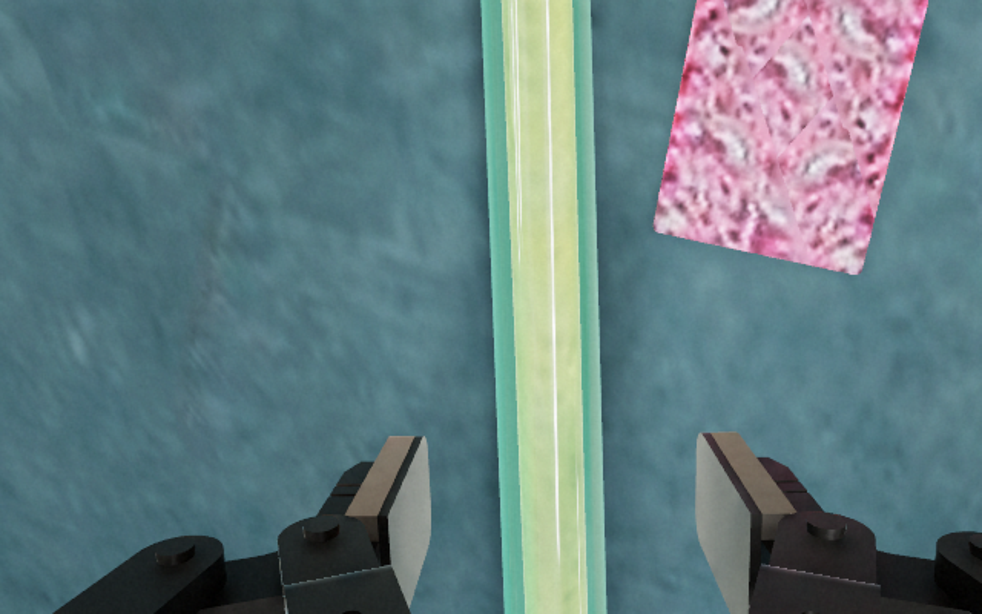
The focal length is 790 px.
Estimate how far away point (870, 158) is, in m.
0.206
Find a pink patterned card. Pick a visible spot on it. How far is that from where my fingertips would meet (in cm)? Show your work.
Where the fingertips would meet: at (562, 489), depth ~ 15.0 cm
Pink patterned card: at (752, 181), depth ~ 20.9 cm
Forward = object depth - fingertip depth = 20.9 - 15.0 = 5.9 cm
Right of the fingertips ~ 5.5 cm
Down from the fingertips ~ -6.7 cm
Total distance = sqrt(forward**2 + right**2 + down**2) = sqrt(5.9**2 + 5.5**2 + (-6.7)**2) = 10.5 cm
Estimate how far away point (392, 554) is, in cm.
11.9
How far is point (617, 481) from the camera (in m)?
0.227
